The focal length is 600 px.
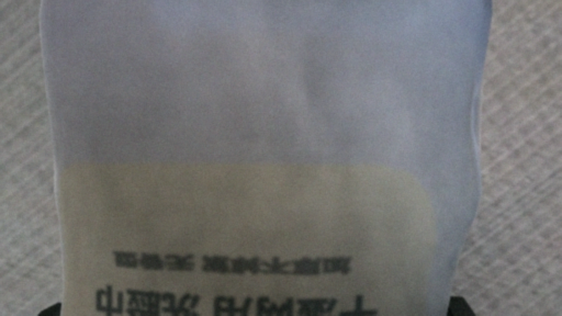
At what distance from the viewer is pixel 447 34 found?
104 mm

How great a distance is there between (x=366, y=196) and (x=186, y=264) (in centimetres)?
3.5

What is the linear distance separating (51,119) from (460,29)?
0.248 ft

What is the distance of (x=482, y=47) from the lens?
0.109m

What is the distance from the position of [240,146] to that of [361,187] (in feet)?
0.074

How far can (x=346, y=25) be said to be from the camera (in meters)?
0.102

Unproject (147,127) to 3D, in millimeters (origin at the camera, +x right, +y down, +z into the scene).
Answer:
(-23, -5, 105)

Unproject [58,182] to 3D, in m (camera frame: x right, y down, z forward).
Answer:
(-0.042, 0.005, 0.114)

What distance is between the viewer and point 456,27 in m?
0.105

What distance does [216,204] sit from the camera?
10.7 cm

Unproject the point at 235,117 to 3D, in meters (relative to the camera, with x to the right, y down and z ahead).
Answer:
(-0.008, -0.007, 0.103)

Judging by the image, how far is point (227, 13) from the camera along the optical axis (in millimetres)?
100

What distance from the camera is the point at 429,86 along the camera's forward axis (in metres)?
0.104

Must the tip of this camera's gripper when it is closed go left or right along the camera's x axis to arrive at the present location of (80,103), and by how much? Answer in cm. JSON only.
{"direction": "left", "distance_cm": 3.3}

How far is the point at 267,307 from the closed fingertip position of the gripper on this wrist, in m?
0.043

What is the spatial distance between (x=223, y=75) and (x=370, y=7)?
27 millimetres

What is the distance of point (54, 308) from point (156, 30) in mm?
74

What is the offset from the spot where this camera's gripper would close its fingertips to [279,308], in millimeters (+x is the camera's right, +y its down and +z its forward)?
(2, -14, -41)

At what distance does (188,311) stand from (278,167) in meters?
0.032

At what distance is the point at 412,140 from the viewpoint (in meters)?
0.105

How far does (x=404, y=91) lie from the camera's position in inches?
4.09
